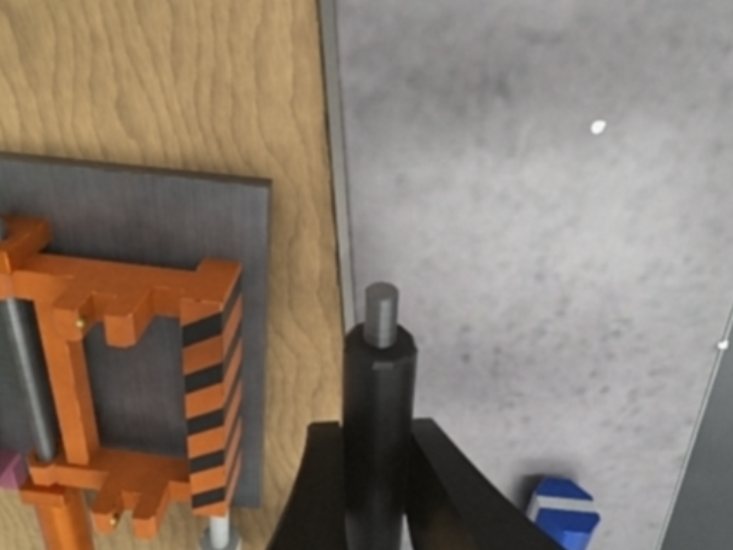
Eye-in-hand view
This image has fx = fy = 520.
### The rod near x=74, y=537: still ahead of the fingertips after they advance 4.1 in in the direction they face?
no

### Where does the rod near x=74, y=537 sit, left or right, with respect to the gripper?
left

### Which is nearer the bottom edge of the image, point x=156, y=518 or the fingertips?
point x=156, y=518

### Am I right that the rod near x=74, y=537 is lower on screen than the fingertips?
yes

